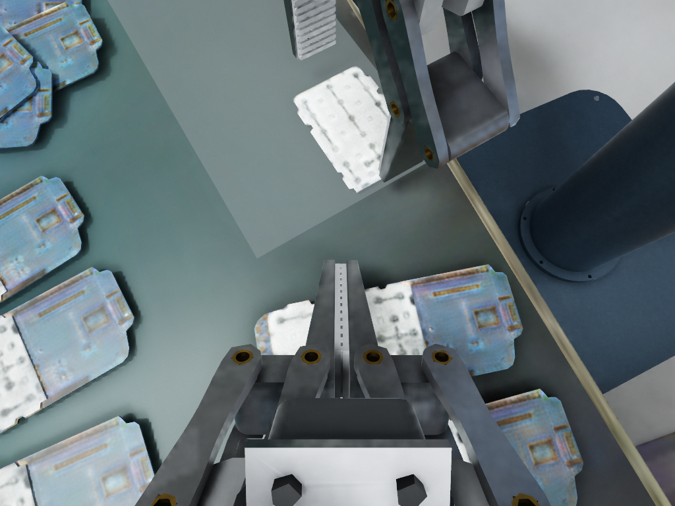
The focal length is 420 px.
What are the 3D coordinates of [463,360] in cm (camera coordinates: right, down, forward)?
(5.8, 5.0, 19.3)

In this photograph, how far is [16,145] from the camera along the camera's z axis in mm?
225

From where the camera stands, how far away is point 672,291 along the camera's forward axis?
2.475 feet

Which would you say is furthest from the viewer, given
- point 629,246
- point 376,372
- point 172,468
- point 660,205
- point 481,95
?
point 629,246

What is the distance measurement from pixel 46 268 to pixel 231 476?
0.168 m

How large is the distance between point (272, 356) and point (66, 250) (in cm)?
14.4

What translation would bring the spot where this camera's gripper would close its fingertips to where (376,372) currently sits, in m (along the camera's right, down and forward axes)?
(0.010, 0.019, -0.065)

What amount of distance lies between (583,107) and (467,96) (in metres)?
0.909

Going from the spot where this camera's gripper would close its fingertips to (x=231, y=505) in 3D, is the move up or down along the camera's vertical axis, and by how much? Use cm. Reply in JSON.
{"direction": "down", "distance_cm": 4.1}

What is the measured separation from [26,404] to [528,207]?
800 millimetres

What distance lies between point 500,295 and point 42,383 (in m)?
0.216

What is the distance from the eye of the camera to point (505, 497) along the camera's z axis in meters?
0.088

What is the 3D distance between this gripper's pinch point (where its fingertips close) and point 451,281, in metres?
0.058

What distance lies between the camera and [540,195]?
2.620 feet

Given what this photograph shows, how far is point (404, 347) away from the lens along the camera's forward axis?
193 mm

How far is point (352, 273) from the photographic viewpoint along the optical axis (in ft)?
0.556

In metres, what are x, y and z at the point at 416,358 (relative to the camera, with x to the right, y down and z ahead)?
(0.024, 0.032, 0.129)

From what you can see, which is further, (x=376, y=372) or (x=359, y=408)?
(x=376, y=372)

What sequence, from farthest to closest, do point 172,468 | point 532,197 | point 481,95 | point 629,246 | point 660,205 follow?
point 532,197
point 629,246
point 660,205
point 481,95
point 172,468

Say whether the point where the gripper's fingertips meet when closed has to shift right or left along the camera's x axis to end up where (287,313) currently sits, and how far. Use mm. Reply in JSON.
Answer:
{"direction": "left", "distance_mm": 25}

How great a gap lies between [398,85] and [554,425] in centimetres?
15.8

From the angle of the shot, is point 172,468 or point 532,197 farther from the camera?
point 532,197

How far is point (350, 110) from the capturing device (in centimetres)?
23.6

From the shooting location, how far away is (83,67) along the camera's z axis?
0.239 m

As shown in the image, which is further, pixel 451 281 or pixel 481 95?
pixel 451 281

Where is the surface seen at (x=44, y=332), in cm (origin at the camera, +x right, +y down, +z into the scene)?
(-13.7, 3.7, 19.6)

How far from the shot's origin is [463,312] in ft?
0.653
